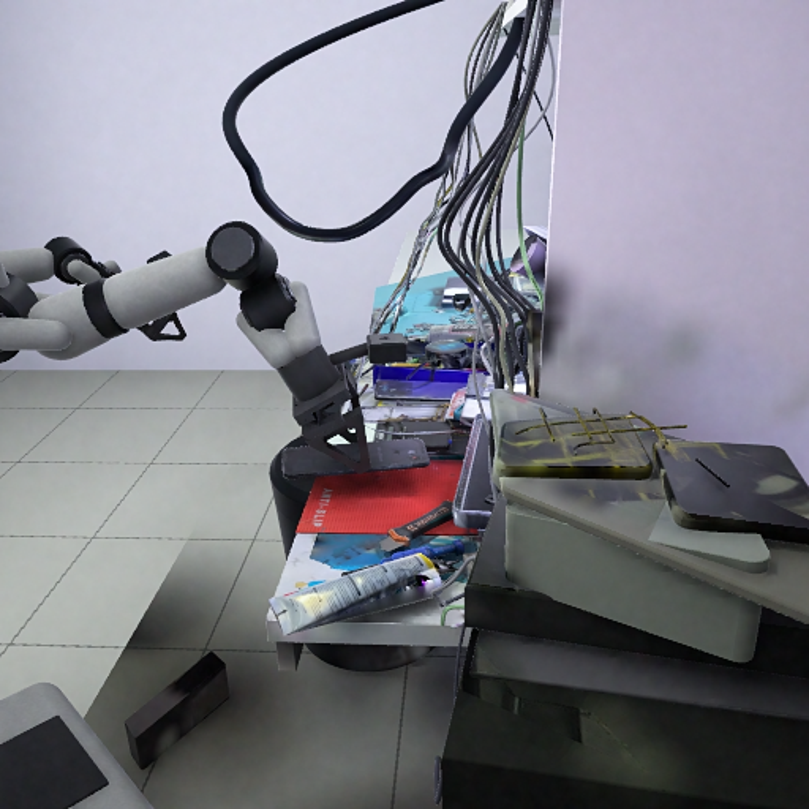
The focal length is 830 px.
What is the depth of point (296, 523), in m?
1.674
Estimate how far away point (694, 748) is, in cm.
45.1
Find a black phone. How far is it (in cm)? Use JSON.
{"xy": [386, 451], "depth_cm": 96.8}
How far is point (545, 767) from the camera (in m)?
0.441
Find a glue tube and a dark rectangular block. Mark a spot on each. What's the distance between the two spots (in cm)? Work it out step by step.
Glue tube: pixel (349, 602), depth ≈ 72.2 cm
Dark rectangular block: pixel (160, 726), depth ≈ 157.7 cm
Offset in the image plane ≈ 60.3 cm
Depth offset = 157.7 − 72.2 = 85.5 cm
Straight-line distance = √(offset in the image plane² + depth offset²) = √(60.3² + 85.5²) = 104.6 cm
